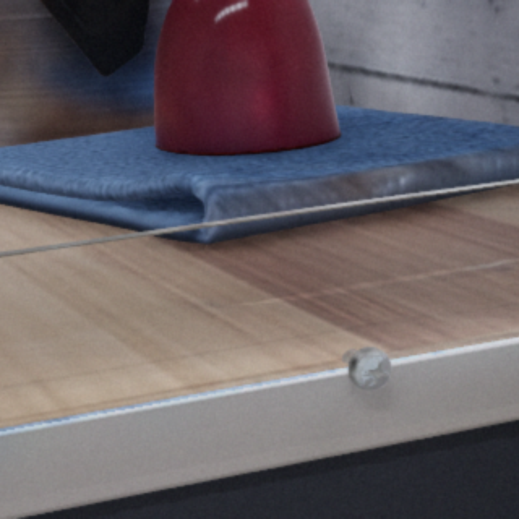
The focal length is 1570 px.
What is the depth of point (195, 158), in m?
0.337
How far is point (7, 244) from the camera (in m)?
0.304
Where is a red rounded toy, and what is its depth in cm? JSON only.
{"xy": [281, 101], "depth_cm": 33.4}
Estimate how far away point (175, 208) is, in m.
0.306
